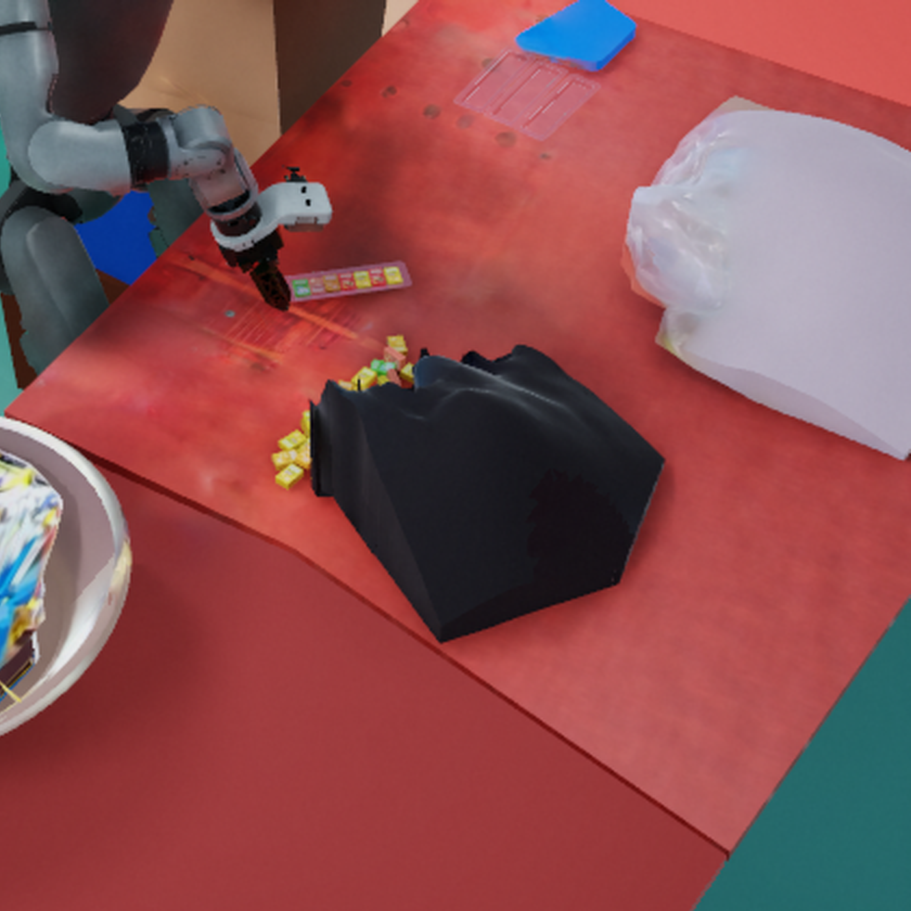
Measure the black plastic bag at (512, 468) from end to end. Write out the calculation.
True size ~ 30.3 cm
Opposite edges: (351, 523), (633, 428)
Size in the image = sqrt((633 - 351)**2 + (523 - 428)**2) = 298 px
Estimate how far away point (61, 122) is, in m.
1.79
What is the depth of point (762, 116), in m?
2.19
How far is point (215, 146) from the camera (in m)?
1.83
